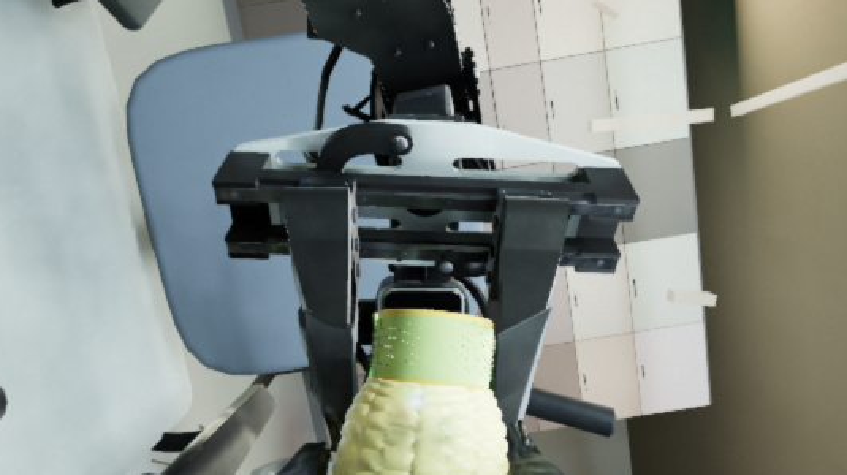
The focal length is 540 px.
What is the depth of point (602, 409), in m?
0.430
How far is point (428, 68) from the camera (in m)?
0.274
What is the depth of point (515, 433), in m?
0.114
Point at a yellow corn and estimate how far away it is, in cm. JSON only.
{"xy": [412, 453], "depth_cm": 9.5}
